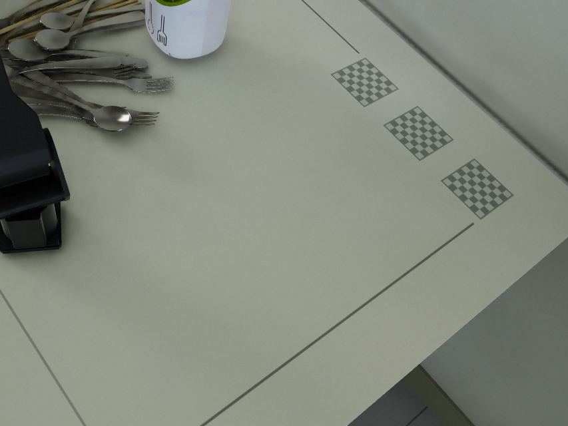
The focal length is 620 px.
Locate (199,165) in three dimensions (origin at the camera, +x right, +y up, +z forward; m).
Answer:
(-0.107, 0.060, 0.790)

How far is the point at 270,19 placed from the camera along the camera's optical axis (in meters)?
0.968

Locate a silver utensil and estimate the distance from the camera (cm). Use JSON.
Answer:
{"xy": [92, 62], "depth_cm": 82.4}

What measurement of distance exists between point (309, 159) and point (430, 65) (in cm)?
29.4

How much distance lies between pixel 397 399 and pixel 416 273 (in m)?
0.798

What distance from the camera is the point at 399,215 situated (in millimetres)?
810

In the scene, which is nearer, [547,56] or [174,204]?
[174,204]

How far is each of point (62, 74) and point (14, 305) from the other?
0.329 meters

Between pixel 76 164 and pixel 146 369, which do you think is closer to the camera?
pixel 146 369

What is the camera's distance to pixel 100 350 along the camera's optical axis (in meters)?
0.637

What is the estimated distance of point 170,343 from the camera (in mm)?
656

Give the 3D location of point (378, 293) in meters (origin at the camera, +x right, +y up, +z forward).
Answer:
(0.112, -0.096, 0.740)

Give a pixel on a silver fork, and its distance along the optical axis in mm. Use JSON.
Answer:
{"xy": [140, 86], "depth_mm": 838}

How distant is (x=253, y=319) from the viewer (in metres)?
0.690

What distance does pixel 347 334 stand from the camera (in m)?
0.703

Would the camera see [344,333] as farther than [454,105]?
No

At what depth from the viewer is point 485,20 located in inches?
35.01

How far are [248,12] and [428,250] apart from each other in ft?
1.522

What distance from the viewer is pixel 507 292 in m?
1.110
